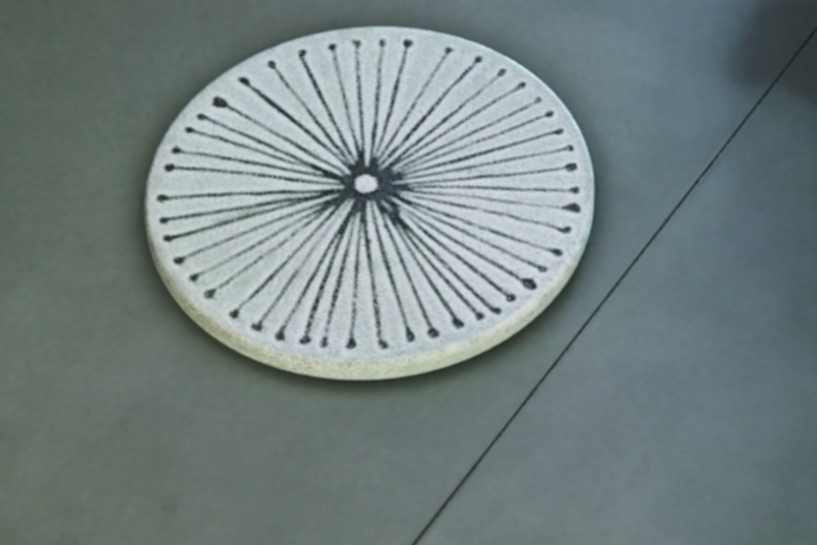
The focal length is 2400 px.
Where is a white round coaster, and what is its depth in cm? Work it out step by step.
Position in the image: (349, 136)
Edge pixels: (144, 203), (593, 203)
Apparent size = 593 - 144 = 449 px
Real size ≈ 10.4 cm
Distance = focal length * real size / apparent size = 2400 * 10.4 / 449 = 55.6 cm
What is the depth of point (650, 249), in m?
0.549
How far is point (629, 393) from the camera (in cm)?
52.5
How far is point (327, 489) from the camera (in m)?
0.516
